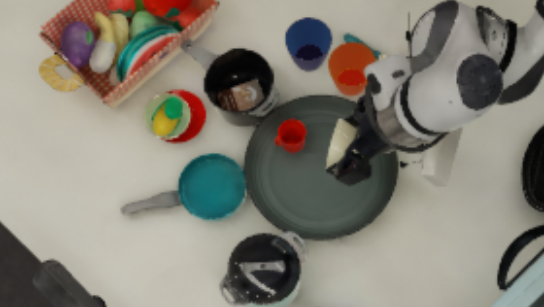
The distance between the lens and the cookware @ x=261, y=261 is 1.67 m.
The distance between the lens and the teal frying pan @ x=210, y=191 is 1.81 m.
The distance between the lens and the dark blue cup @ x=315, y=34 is 1.86 m.
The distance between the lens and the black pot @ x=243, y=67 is 1.86 m.
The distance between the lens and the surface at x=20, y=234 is 1.80 m.
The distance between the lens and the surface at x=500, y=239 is 1.76 m.
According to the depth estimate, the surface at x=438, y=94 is 1.40 m from the camera.
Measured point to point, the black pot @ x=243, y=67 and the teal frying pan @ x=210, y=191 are 0.22 m apart.
